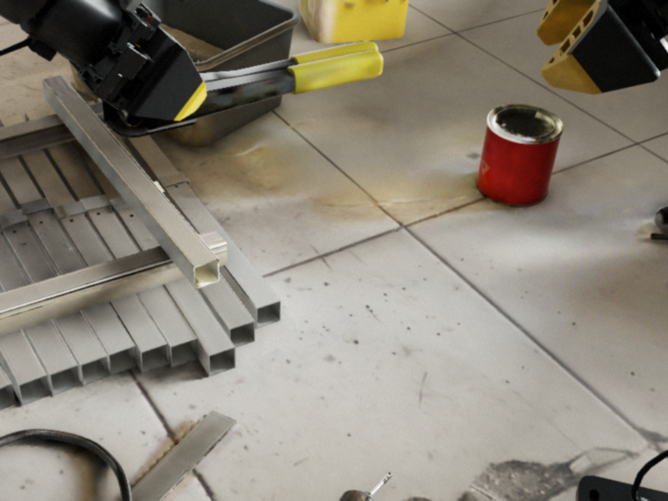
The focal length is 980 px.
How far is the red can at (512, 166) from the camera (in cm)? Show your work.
Real span ≈ 6.7 cm
Opposite edges: (480, 160), (551, 174)
Span in the image = sqrt((551 - 480)^2 + (174 - 160)^2) = 72 px
Distance from the camera = focal length * real span / span in the image = 980 * 6.7 / 72 = 91.2 cm
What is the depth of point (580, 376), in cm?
76.1
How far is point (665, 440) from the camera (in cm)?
70.9
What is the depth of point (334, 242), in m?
0.896
